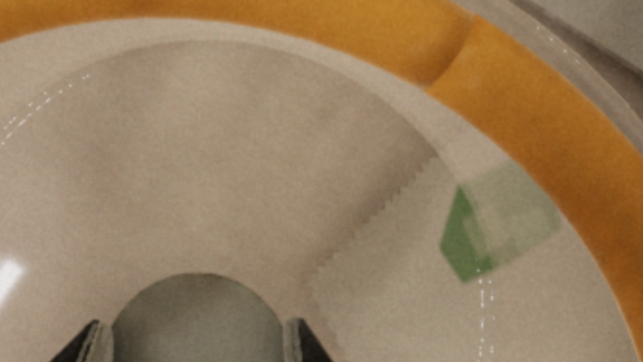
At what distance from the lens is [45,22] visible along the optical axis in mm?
61

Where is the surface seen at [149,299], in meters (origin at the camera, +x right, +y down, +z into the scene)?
(-0.034, 0.023, 0.105)

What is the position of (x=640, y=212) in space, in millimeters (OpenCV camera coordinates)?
(35, 3, 70)

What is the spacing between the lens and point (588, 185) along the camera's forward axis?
0.069 meters

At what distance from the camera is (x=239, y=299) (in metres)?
0.107

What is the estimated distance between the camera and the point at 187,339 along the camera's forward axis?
10.5 cm

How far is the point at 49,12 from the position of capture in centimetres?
6.0

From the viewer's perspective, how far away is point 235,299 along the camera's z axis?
0.107 m

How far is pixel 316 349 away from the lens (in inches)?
3.69

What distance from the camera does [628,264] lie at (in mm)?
73

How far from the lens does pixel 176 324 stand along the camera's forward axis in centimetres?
10.5
